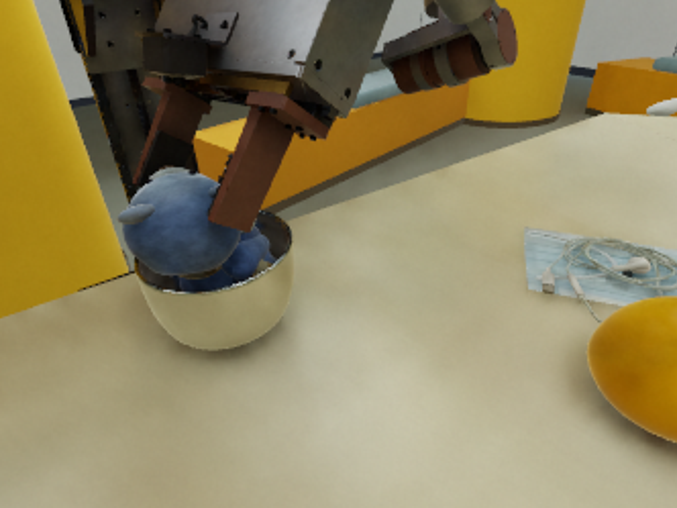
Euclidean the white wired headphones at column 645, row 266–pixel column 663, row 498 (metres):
0.18
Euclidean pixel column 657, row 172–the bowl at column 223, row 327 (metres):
0.55
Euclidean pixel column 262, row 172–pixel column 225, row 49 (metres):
0.07
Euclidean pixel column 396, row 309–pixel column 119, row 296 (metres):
0.23
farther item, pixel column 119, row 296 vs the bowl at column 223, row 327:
pixel column 119, row 296
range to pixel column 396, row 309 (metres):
0.31
